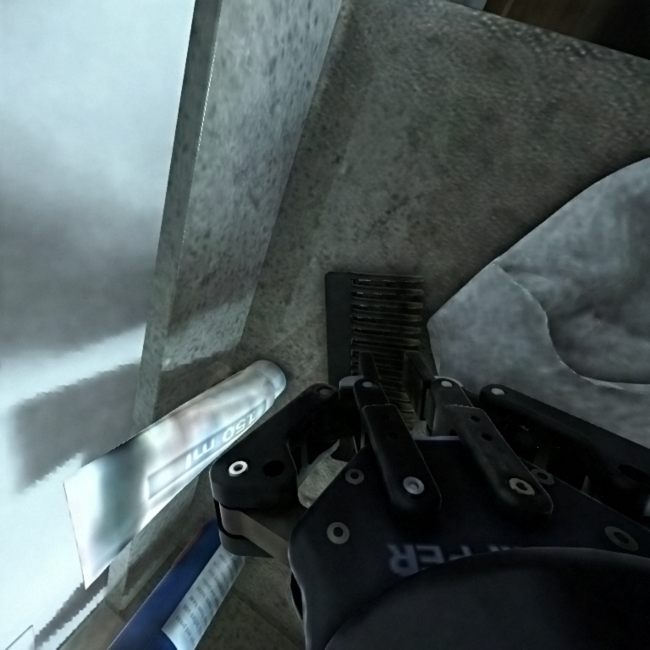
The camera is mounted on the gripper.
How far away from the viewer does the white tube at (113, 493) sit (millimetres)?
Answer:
Approx. 119 mm
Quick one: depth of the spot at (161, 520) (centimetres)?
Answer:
Approx. 27.8 cm
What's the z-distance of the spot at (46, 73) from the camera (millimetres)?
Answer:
Approx. 79 mm
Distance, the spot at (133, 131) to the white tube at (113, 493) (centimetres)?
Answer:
Approx. 14.3 cm
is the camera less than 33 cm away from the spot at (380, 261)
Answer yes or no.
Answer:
Yes
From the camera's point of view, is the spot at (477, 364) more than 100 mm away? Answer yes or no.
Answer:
Yes
